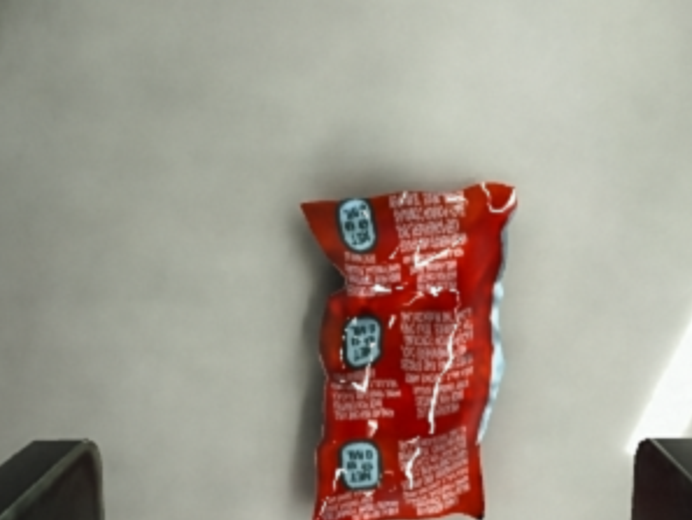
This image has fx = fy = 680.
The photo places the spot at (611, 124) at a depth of 123 millimeters.
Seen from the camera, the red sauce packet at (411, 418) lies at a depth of 123 millimeters.
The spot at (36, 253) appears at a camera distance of 132 millimeters.
